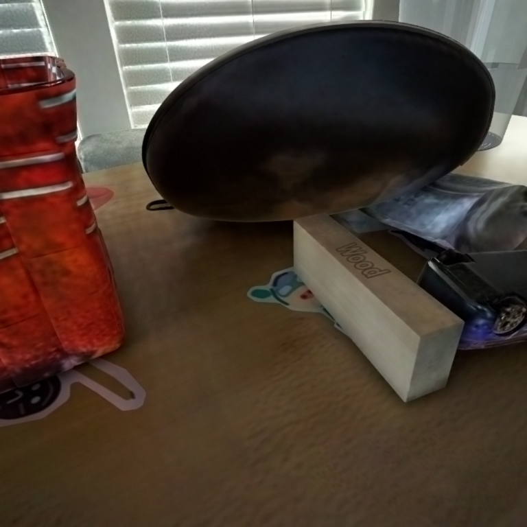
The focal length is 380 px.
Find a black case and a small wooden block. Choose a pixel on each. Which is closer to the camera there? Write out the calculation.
Black case: pixel (424, 99), depth ≈ 14.0 cm
Small wooden block: pixel (411, 324), depth ≈ 10.1 cm
Comparison: 10.1 < 14.0
Answer: small wooden block
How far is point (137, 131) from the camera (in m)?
1.08
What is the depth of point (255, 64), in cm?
14.6
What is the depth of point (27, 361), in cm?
11.6
